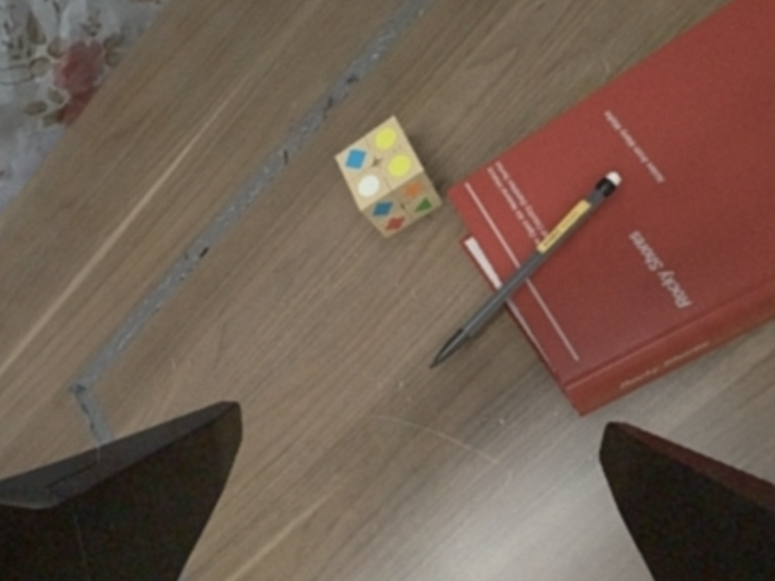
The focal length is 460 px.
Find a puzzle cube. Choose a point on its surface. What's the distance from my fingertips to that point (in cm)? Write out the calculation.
Where the fingertips would meet: pixel (420, 433), depth ~ 11.2 cm
Puzzle cube: pixel (370, 160), depth ~ 31.1 cm
Ahead = object depth - fingertip depth = 31.1 - 11.2 = 19.9 cm
Right of the fingertips ~ -2.0 cm
Down from the fingertips ~ -14.9 cm
Straight-line distance = sqrt(ahead**2 + right**2 + down**2) = sqrt(19.9**2 + (-2.0)**2 + (-14.9)**2) = 24.9 cm
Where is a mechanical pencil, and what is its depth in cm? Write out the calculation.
Pixel: (605, 185)
Edge pixels: (433, 362), (617, 174)
Span in the image = sqrt((617 - 433)**2 + (362 - 174)**2) = 263 px
True span ~ 14.6 cm
Distance from the camera = focal length * true span / span in the image = 460 * 14.6 / 263 = 25.5 cm
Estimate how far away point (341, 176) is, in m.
0.378
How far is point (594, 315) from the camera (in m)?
0.255
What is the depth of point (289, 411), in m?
0.360
